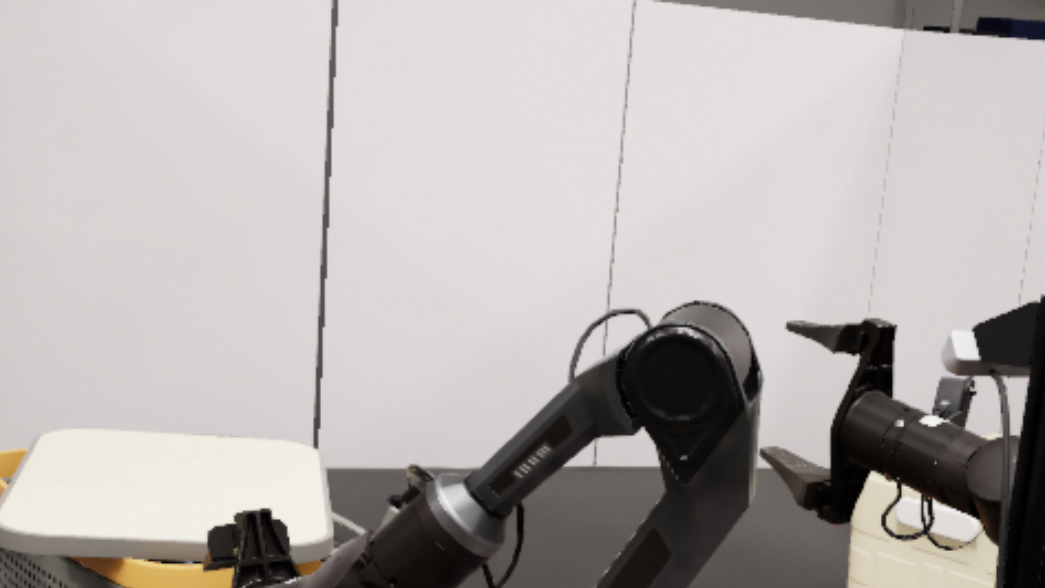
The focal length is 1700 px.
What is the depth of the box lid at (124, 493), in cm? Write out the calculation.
Real size ≈ 24.8 cm
Edges: (4, 489), (328, 502)
Apparent size = sqrt((328 - 4)^2 + (502 - 489)^2) = 324 px
Distance = focal length * real size / apparent size = 1700 * 24.8 / 324 = 130.1 cm
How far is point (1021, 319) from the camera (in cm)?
102.7
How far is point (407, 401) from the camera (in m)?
2.325
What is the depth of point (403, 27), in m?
2.189
